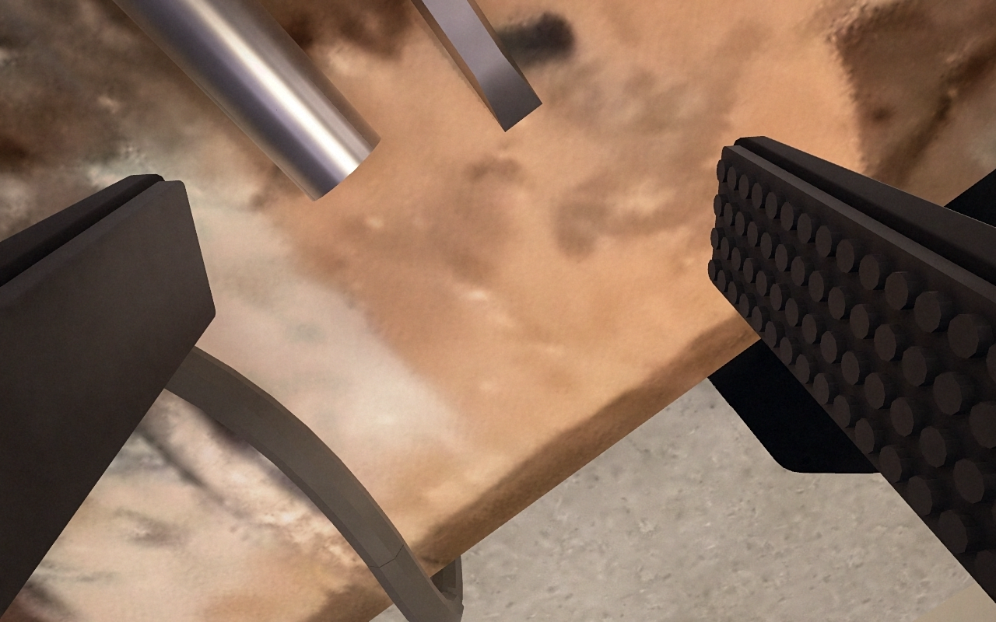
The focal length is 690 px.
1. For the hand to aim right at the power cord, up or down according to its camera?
down
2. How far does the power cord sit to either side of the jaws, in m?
0.014 metres left
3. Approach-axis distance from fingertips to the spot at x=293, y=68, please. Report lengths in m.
0.029 metres
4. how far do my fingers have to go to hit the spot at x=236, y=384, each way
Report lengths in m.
0.046 metres left, 0.043 metres down, 0.021 metres forward
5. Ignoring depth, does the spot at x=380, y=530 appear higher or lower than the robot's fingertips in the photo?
lower
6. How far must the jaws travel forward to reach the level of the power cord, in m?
0.017 metres
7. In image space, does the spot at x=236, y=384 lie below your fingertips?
yes
